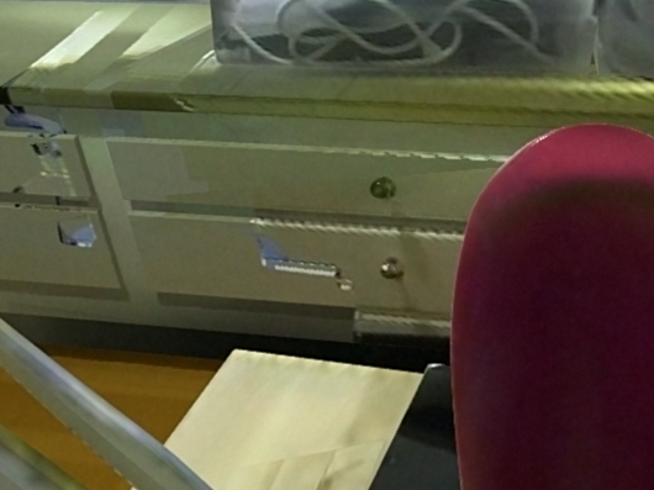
estimated depth of the pink spoon at (562,441) - 0.06 meters
estimated depth of point (298,404) - 0.42 meters
estimated depth of point (254,388) - 0.44 meters
estimated depth of point (273,398) - 0.43 meters
